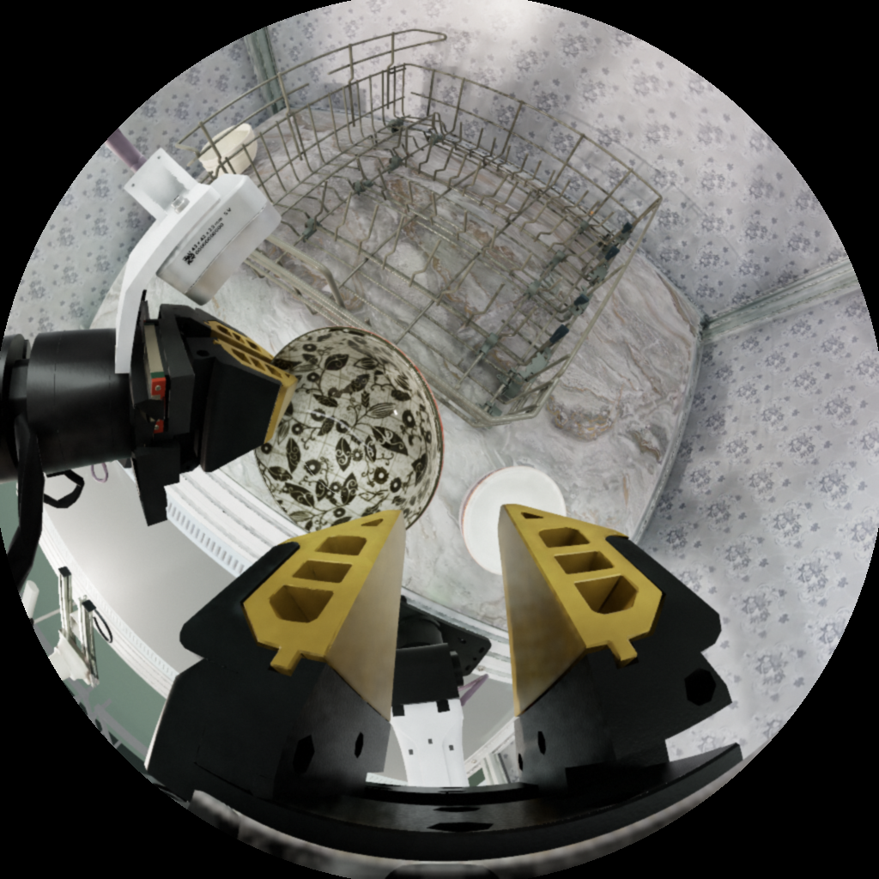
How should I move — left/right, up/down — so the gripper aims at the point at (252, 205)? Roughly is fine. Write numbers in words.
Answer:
six centimetres left and ten centimetres up
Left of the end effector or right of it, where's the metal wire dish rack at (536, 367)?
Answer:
right
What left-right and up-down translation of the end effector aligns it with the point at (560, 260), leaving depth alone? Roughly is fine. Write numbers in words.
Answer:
sixteen centimetres right and eleven centimetres up
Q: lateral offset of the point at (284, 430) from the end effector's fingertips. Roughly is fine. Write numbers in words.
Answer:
ten centimetres left
